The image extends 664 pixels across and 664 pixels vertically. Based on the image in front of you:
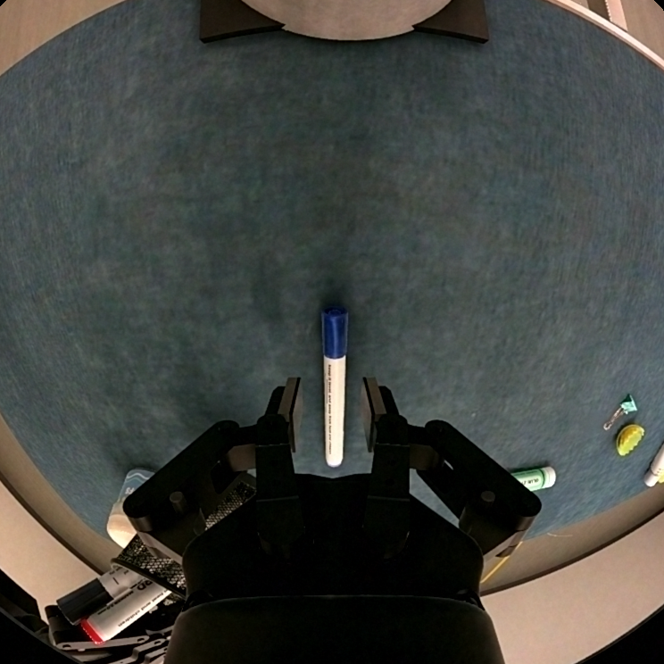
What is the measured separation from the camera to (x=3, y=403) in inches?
10.14

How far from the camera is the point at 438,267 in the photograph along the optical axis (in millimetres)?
195

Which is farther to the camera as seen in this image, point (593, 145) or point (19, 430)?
point (19, 430)

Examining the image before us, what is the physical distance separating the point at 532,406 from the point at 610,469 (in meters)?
0.313

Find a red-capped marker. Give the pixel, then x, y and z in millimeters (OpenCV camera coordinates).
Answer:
(144, 592), at (-98, 137, 107)

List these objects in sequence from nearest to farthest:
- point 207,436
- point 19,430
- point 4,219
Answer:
point 207,436, point 4,219, point 19,430

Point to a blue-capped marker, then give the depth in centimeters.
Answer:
(334, 370), 21.1 centimeters

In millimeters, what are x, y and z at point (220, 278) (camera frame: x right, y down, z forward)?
(-72, -35, 196)

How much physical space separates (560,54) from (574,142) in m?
0.068

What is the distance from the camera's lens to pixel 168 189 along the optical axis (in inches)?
6.57

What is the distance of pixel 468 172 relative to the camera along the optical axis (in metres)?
0.166

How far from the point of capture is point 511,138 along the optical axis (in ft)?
0.504

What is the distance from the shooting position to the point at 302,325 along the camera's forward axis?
212 millimetres

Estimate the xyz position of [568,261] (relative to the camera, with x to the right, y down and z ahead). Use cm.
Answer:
(18.0, -5.3, 19.1)

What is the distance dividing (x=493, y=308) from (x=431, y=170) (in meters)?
0.106

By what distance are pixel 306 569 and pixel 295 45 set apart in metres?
0.233

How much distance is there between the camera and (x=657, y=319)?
215 mm

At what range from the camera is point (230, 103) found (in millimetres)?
145

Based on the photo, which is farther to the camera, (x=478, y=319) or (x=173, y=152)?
(x=478, y=319)
